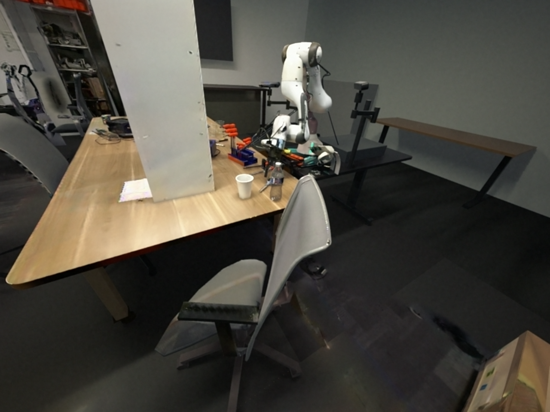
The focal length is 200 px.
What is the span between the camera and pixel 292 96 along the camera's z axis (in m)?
1.055

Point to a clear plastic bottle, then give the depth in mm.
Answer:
[278,183], 995 mm

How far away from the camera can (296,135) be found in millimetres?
1122

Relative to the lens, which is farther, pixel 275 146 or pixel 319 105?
pixel 319 105

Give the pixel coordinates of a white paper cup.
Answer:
(245, 188)

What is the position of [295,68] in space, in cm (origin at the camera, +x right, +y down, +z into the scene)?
(10.3, -68.5, 100.2)

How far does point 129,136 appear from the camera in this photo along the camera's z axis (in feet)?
5.764

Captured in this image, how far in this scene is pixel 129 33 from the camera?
659 millimetres

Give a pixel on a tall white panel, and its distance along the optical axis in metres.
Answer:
[163,46], 0.715 metres

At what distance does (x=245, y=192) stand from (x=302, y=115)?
0.514 meters

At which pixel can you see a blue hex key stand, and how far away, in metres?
(249,156), 1.465 metres

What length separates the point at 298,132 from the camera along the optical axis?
3.634 feet

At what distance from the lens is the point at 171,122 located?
0.844 meters

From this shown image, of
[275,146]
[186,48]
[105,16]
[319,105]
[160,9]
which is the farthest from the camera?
[319,105]

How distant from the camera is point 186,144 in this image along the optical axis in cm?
91.8

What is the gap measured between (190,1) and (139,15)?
6.91 inches

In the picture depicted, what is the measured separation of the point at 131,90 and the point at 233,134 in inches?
27.70

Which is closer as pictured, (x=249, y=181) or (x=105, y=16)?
(x=105, y=16)

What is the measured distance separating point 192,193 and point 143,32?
0.637m

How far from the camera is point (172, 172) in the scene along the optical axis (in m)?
0.947

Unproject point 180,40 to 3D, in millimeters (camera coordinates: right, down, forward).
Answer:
(-342, -598, 729)
